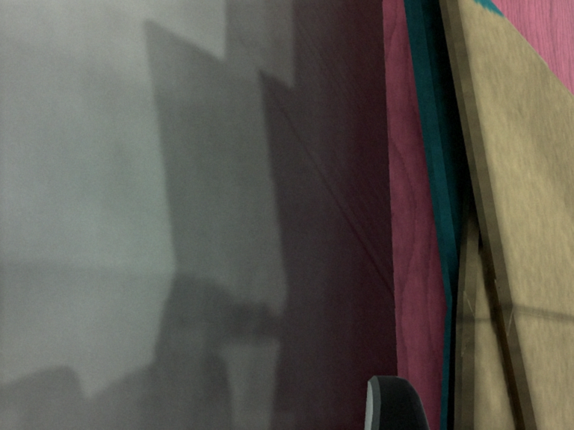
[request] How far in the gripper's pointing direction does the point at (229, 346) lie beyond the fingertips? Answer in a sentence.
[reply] The remaining forward travel before the fingers are even with the point at (229, 346) is 7.5 cm.
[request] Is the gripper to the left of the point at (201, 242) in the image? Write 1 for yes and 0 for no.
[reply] 0
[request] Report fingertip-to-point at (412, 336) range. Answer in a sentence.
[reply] From the end effector fingertips to the point at (412, 336) it is 4.9 cm.
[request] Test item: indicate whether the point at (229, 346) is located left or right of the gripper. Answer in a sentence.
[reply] The lateral correction needed for the point at (229, 346) is to the left.
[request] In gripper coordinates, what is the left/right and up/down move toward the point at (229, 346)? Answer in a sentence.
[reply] To center the point at (229, 346) on the tool axis, the gripper moves 5.9 cm to the left and 2.7 cm down.
